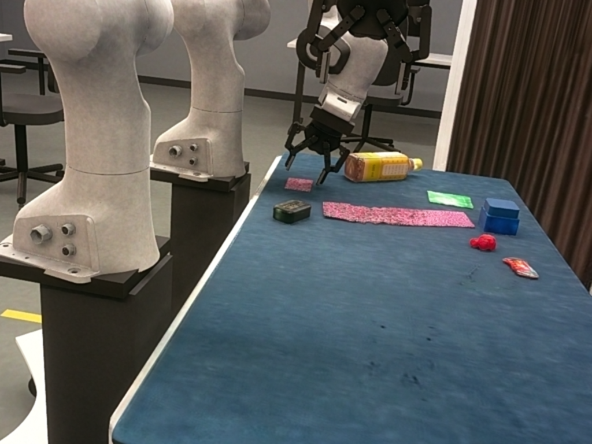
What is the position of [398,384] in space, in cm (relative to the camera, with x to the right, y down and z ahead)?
(11.5, 18.4, 68.9)

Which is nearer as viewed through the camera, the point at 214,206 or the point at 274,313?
the point at 274,313

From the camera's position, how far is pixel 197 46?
3.894 ft

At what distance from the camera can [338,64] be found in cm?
121.5

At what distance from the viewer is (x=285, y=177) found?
140.9cm

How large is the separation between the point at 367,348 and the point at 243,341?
153 mm

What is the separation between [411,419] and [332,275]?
337 mm

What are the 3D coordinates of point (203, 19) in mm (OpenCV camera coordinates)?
(-172, -375, 1133)

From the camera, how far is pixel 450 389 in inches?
27.15

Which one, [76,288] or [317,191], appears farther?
[317,191]

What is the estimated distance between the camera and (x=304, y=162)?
155.6 cm

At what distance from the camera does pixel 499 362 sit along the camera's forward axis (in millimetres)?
754

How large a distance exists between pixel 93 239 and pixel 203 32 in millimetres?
526

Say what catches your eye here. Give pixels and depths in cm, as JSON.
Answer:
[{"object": "yellow tea bottle", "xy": [358, 166], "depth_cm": 140.8}, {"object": "blue block", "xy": [494, 219], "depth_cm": 118.6}, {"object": "playing card", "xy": [341, 207], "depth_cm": 123.1}]

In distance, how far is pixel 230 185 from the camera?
1287 mm

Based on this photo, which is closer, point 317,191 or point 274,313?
point 274,313

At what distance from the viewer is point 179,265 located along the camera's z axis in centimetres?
137.2

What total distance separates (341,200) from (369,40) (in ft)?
1.078
